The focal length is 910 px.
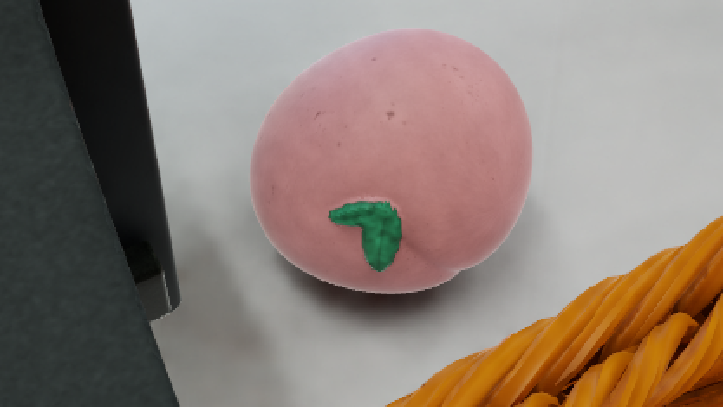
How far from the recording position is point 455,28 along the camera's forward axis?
0.307 m

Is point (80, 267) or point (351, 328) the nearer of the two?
point (80, 267)

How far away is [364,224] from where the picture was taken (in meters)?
0.192

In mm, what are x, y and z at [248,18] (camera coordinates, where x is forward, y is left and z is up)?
(322, 40, 65)

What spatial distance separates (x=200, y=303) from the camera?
0.738 feet

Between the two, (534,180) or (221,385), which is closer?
(221,385)

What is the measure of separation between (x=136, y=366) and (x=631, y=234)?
0.184 meters

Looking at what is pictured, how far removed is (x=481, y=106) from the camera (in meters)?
0.194

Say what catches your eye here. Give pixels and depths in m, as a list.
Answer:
- pink peach (406, 130): 0.190 m

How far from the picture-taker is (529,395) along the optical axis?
0.104 metres

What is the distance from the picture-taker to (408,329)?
0.214 metres

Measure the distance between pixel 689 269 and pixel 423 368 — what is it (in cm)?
10.4

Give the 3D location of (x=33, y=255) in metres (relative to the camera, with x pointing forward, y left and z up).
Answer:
(0.071, 0.025, -0.004)

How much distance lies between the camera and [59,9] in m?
0.103

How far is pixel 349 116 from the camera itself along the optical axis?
0.635 feet

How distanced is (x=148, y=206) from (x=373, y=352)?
82 mm

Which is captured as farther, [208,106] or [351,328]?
[208,106]

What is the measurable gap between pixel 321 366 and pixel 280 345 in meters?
0.012
